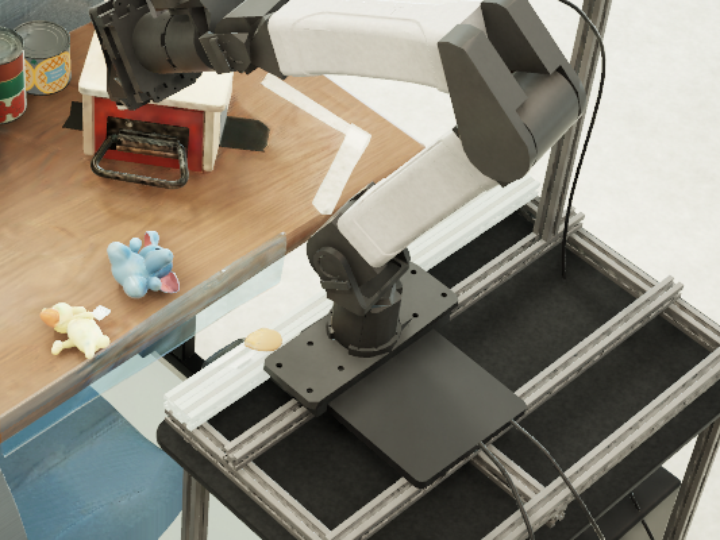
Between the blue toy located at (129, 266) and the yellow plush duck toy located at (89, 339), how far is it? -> 0.3 feet
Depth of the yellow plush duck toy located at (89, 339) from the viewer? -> 5.7 feet
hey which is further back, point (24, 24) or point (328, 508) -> point (24, 24)
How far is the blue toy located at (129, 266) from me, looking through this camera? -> 5.9 feet
